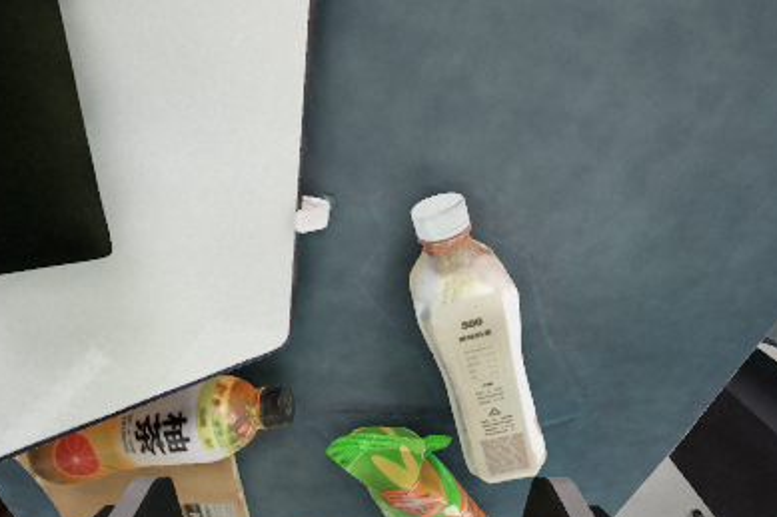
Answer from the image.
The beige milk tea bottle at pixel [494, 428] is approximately 52 millimeters in width.
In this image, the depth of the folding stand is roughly 203 millimeters.
